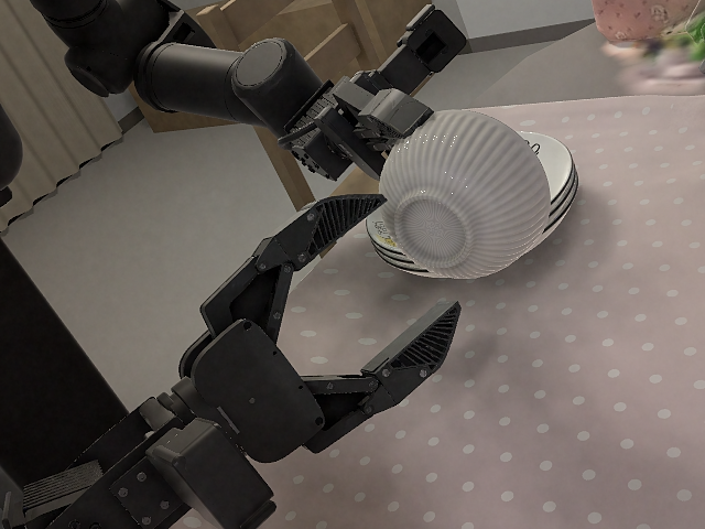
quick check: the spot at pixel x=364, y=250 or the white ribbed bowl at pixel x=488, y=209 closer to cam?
the white ribbed bowl at pixel x=488, y=209
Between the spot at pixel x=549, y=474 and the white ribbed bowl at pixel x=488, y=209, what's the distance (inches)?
7.4in
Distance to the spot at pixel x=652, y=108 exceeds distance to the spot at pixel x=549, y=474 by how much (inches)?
12.5in
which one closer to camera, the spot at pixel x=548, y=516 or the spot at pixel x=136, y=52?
the spot at pixel x=548, y=516
